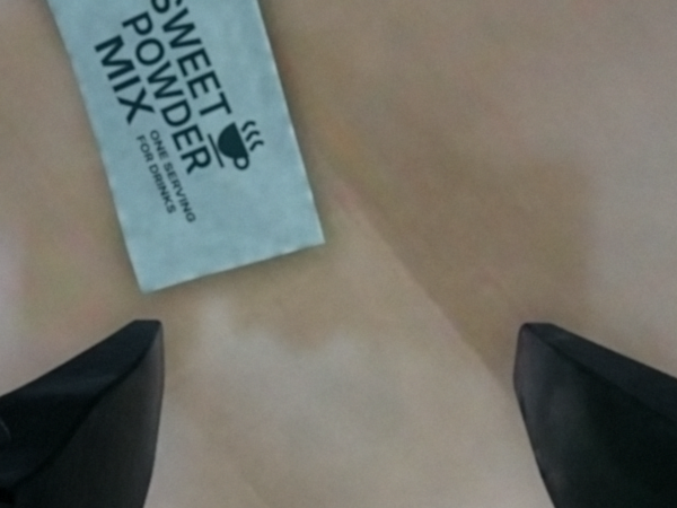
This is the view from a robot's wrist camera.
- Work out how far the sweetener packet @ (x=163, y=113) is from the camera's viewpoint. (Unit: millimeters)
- 122 millimeters.
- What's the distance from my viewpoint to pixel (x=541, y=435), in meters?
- 0.102 meters.
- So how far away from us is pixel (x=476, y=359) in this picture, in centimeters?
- 14.0 centimeters.
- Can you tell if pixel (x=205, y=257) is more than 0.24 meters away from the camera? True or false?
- False.
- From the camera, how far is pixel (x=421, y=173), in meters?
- 0.132 meters.
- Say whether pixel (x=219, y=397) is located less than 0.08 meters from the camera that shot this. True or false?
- False.
